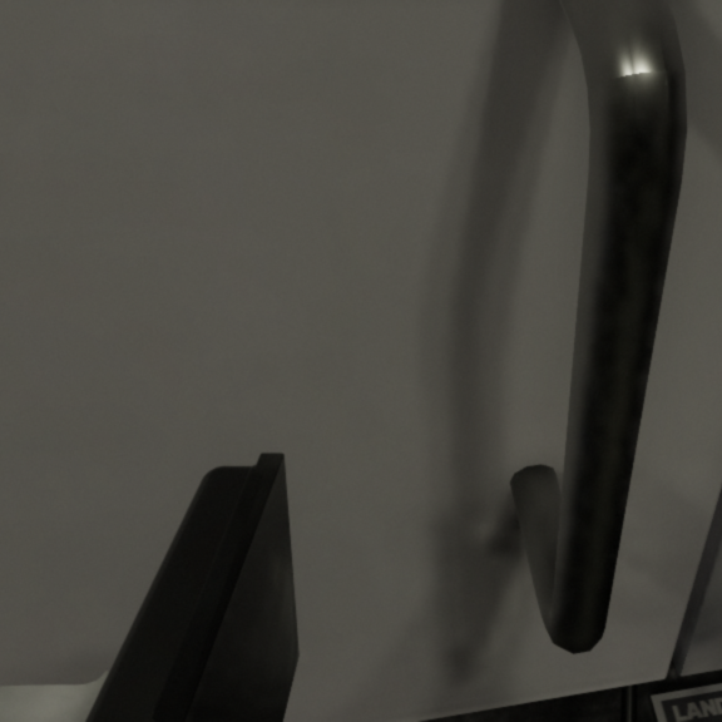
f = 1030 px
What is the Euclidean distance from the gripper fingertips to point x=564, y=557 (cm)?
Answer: 3.2
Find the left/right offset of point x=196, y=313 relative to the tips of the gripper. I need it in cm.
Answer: left: 3.9
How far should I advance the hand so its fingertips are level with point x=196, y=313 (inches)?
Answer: 1.6
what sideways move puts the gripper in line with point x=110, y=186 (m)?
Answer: left: 0.044
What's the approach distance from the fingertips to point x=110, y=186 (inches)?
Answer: 1.1
